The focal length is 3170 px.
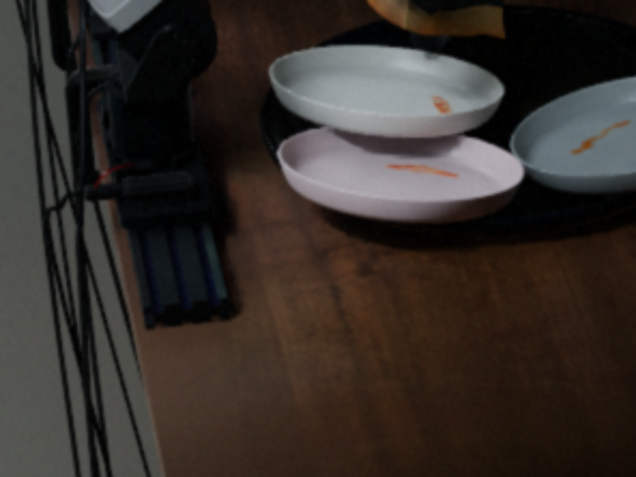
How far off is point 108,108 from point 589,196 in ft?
1.241

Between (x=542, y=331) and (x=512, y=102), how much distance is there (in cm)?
33.4

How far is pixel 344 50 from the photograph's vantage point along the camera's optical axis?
8.412 ft

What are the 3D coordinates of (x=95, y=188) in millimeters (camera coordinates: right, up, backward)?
(-164, 37, -2347)

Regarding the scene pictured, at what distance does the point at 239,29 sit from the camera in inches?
105.00

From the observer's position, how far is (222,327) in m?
2.254

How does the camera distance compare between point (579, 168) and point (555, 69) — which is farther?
point (555, 69)

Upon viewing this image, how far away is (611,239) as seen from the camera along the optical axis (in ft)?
7.665

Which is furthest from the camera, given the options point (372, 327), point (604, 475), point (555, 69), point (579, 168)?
point (555, 69)

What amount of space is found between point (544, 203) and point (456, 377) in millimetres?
236

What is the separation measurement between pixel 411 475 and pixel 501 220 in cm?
30.1

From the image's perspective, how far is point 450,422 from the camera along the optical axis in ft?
7.005

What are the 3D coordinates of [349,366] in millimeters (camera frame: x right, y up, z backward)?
(22, -89, -2202)

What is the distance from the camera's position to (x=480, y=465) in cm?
208.9

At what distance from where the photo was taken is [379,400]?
2162 mm

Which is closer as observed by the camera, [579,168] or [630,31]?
[579,168]

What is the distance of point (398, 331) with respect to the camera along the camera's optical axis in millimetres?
2238
